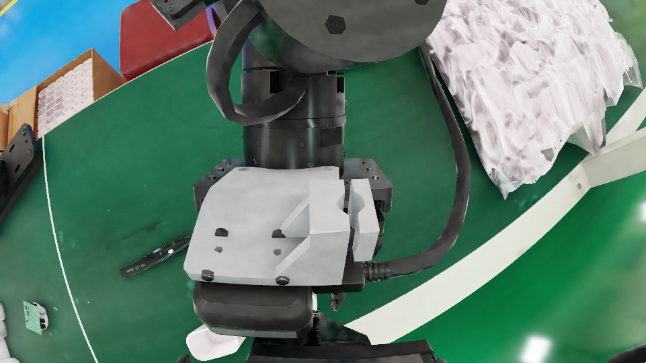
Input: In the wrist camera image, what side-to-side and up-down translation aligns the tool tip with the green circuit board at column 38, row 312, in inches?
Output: left by 13.7; down by 3.8
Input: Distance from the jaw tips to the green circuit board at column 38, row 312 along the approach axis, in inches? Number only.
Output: 1.7
